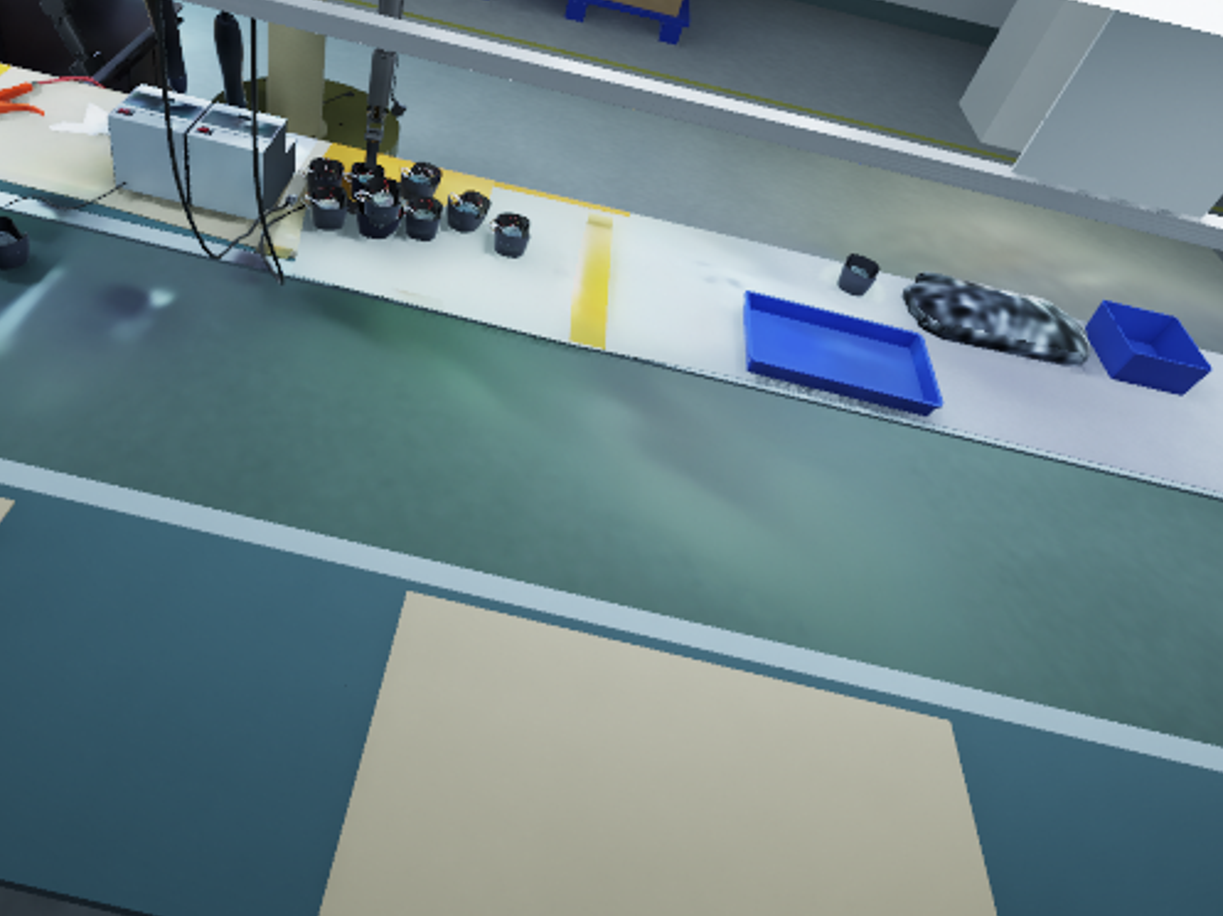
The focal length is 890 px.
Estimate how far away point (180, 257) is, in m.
1.528
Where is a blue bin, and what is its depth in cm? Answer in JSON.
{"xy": [1160, 368], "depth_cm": 170.7}
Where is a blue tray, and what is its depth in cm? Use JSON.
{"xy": [899, 365], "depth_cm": 164.6}
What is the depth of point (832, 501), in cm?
138.0
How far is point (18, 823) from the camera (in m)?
0.854
